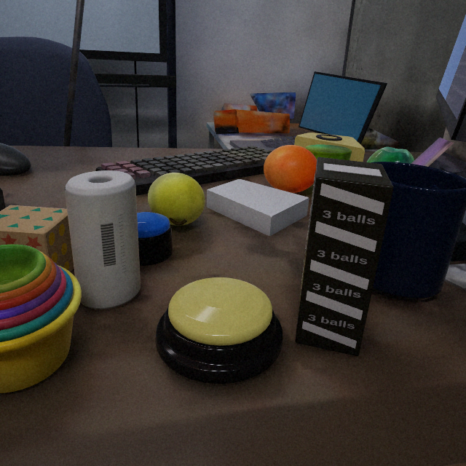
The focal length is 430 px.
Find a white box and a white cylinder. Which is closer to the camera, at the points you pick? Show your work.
White box: at (271, 204), depth ≈ 49.2 cm
White cylinder: at (111, 251), depth ≈ 30.8 cm
Compare the depths: 30.8 < 49.2
Closer: white cylinder
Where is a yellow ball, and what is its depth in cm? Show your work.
Location: (181, 208)
Opposite edges: (153, 182), (200, 214)
Size in the image = √((200 − 153)² + (214 − 182)²) = 57 px
Physical size ≈ 6.3 cm
Distance from the camera = focal length × physical size / size in the image = 430 × 6.3 / 57 = 47.5 cm
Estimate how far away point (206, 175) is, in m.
0.624
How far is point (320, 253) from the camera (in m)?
0.268
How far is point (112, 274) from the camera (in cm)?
31.5
